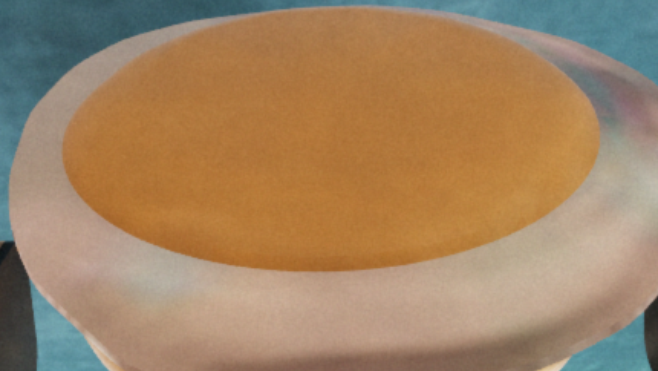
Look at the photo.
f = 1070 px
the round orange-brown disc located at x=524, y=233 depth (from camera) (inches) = 4.5
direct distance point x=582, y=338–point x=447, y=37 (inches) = 2.1
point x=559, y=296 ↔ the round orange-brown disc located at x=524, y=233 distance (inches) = 0.4
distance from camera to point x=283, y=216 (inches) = 4.4
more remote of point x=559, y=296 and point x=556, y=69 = point x=556, y=69
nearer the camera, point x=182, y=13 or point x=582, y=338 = point x=582, y=338
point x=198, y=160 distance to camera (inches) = 4.7
